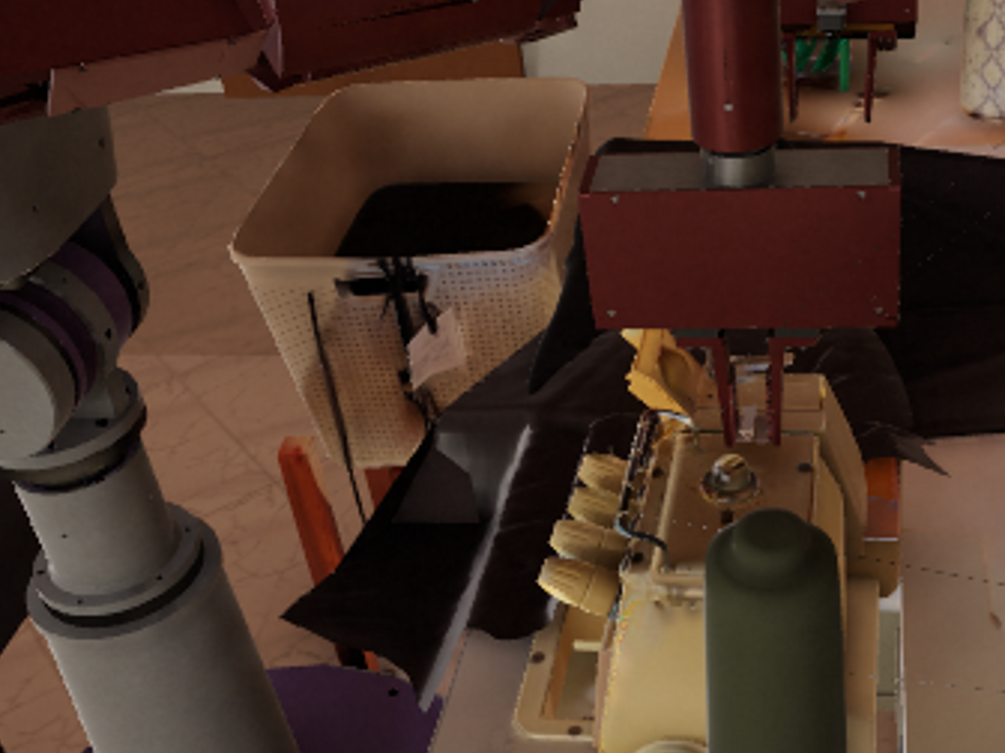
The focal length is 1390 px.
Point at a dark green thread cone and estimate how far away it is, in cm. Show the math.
Location: (755, 572)
Opposite edges: (706, 699), (845, 695)
Apparent size = √((845 − 706)² + (699 − 695)²) = 139 px
True size ≈ 5.1 cm
Depth = focal length × true size ÷ apparent size = 1390 × 5.1 ÷ 139 = 51.0 cm
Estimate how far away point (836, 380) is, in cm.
117.4
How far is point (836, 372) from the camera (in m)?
1.184
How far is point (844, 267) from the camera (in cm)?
70.7
